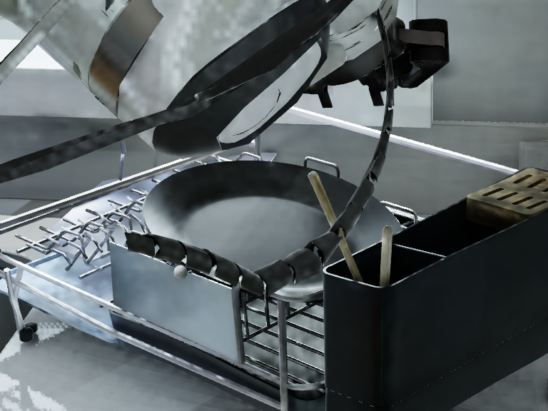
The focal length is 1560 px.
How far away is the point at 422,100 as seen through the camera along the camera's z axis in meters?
1.68

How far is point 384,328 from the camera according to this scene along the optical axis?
3.716 ft

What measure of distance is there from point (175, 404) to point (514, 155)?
0.53 m

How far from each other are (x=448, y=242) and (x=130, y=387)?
0.32 metres

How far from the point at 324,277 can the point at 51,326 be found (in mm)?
437

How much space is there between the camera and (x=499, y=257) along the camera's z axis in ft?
3.96

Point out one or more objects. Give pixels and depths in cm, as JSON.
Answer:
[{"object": "wooden utensil", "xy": [388, 230], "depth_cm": 106.9}]

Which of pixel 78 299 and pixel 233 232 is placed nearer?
pixel 233 232

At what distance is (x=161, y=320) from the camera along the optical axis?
1.30 metres

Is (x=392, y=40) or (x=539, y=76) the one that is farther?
(x=539, y=76)

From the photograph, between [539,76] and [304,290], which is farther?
[539,76]

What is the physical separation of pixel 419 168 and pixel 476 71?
0.404 feet

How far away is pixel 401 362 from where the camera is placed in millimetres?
1153

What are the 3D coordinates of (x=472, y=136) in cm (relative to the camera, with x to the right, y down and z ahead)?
(21.5, -7.5, 168.6)

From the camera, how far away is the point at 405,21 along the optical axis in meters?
1.66

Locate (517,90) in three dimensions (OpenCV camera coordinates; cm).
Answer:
(26.2, -12.3, 167.4)

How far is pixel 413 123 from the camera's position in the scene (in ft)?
5.54

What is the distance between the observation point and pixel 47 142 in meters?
1.78
